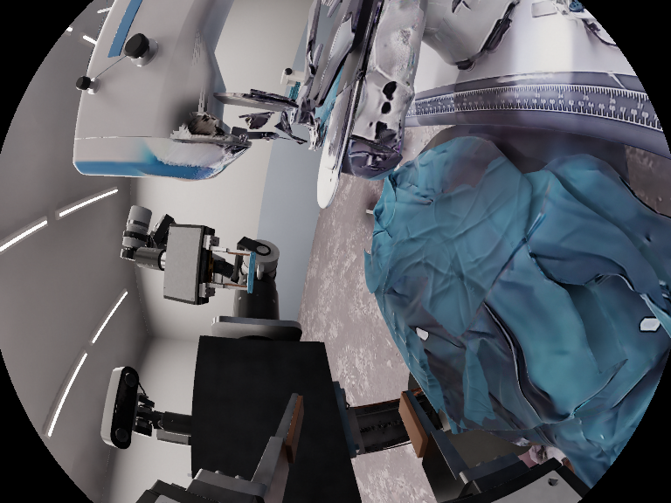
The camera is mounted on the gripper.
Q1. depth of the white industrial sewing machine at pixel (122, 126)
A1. From the viewpoint of this photo, the white industrial sewing machine at pixel (122, 126) is 0.115 m away.

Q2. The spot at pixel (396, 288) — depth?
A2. The spot at pixel (396, 288) sits 0.350 m from the camera.

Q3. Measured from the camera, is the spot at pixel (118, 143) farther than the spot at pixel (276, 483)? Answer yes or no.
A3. Yes

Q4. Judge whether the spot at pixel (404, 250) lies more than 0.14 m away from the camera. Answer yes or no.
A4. Yes

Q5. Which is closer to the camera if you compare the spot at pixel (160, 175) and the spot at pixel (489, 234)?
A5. Looking at the spot at pixel (160, 175) and the spot at pixel (489, 234), the camera sits closer to the spot at pixel (160, 175).

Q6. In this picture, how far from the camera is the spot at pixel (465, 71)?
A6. The depth of the spot at pixel (465, 71) is 0.205 m.

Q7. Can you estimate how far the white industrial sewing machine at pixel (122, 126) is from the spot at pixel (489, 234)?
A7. distance from the spot at pixel (489, 234) to the white industrial sewing machine at pixel (122, 126) is roughly 0.338 m

